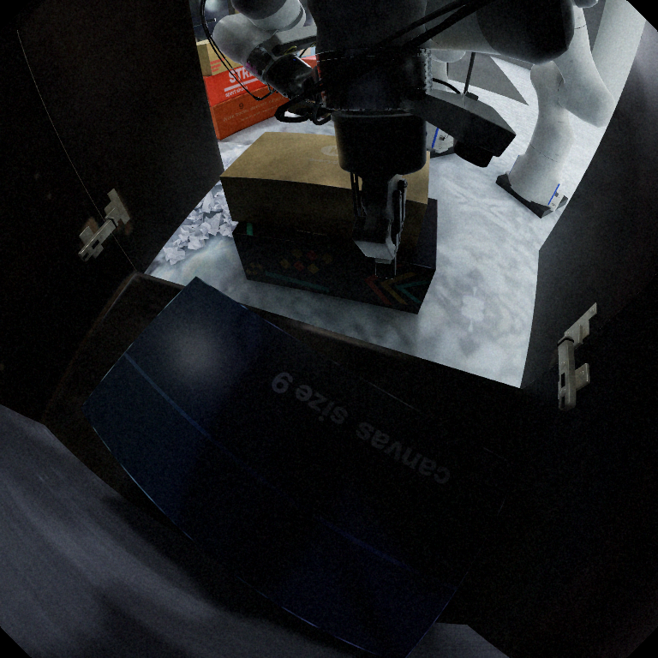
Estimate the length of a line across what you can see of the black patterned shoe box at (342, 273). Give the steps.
True size ≈ 30.4 cm
Endpoints: (238, 252), (427, 291)
Size in the image = √((427 − 238)² + (291 − 252)²) = 193 px
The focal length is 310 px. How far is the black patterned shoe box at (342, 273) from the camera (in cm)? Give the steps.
Distance = focal length × true size / size in the image = 310 × 30.4 / 193 = 48.8 cm
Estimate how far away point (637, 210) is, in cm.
17.0
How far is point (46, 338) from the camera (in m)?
0.285
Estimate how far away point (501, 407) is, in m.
0.314
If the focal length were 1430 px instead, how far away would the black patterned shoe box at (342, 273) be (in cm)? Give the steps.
Distance = focal length × true size / size in the image = 1430 × 30.4 / 193 = 225.2 cm
